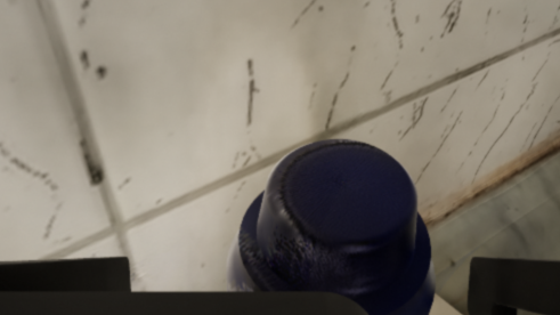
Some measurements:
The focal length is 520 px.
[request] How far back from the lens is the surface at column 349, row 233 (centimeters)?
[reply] 9.7
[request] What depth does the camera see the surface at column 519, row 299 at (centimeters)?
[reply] 10.3
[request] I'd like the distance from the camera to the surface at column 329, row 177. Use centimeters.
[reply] 10.7
